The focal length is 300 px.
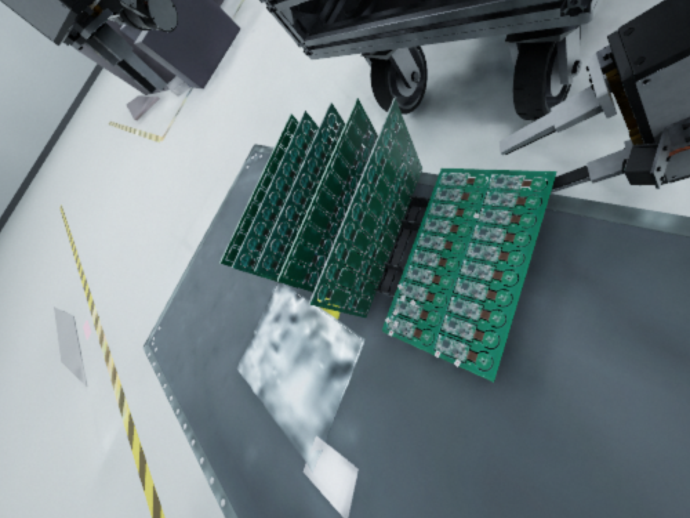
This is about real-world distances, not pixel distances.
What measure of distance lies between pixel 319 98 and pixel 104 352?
4.368ft

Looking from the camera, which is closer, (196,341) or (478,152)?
(478,152)

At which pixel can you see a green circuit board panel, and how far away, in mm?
[413,292], 347 mm

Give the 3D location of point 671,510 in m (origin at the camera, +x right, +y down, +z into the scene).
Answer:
(0.239, 0.183, 0.195)

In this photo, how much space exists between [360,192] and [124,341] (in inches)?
54.17

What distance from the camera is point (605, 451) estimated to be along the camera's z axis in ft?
0.744

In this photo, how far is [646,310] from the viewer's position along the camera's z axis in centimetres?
23.4

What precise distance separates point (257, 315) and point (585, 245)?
50.7 cm

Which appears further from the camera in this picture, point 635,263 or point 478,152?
point 478,152

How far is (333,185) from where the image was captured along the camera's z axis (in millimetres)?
346

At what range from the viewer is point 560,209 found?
0.302 metres

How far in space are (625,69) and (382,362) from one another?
1.156ft

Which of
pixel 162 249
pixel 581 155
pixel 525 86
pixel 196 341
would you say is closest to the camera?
pixel 525 86

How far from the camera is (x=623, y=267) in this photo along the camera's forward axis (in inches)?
9.96

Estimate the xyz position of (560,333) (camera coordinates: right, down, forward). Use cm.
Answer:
(21.1, 7.2, 27.0)

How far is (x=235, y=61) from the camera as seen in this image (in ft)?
5.566

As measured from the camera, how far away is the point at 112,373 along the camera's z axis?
127.3 cm

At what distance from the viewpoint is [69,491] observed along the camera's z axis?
116.0 centimetres
